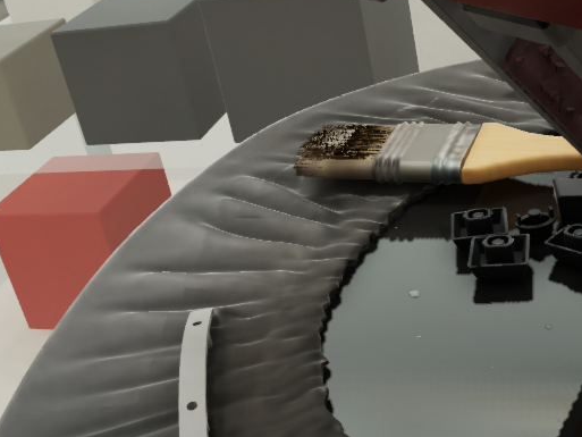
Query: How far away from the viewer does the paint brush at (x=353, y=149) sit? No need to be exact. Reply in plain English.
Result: The picture puts the paint brush at (x=353, y=149) at a depth of 37cm.
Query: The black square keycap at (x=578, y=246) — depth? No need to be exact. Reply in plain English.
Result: From where the picture was taken, the black square keycap at (x=578, y=246) is about 30cm away.
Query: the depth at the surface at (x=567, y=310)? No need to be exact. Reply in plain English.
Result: The surface at (x=567, y=310) sits 28cm from the camera.
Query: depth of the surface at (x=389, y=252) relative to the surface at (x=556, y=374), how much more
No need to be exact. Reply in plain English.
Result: The distance from the camera to the surface at (x=389, y=252) exceeds that to the surface at (x=556, y=374) by 7cm.
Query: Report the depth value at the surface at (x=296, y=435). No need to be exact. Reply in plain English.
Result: From where the picture was taken, the surface at (x=296, y=435) is about 26cm away.
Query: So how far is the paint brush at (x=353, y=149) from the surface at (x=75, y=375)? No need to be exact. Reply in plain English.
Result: The segment joining the paint brush at (x=353, y=149) and the surface at (x=75, y=375) has a length of 13cm.
